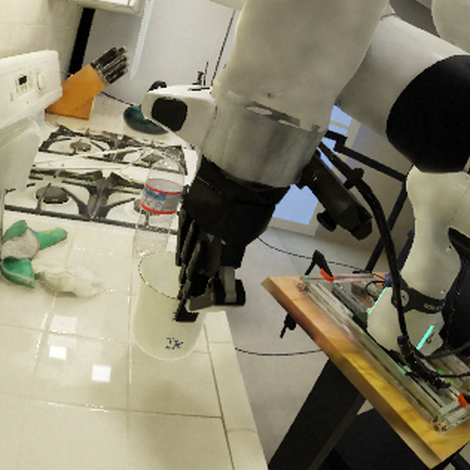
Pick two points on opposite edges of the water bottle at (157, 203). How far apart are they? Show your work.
True size ≈ 6.3 cm
Edges: (141, 199), (178, 208)
Apparent size = √((178 - 141)² + (208 - 199)²) = 38 px
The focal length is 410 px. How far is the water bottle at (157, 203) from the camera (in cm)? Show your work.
Depth = focal length · true size / apparent size = 410 · 6.3 / 38 = 68.0 cm
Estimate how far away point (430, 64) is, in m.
0.233
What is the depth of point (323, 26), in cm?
20.2
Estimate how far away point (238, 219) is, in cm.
29.5
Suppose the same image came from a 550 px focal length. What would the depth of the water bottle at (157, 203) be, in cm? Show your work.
Depth = focal length · true size / apparent size = 550 · 6.3 / 38 = 91.2 cm
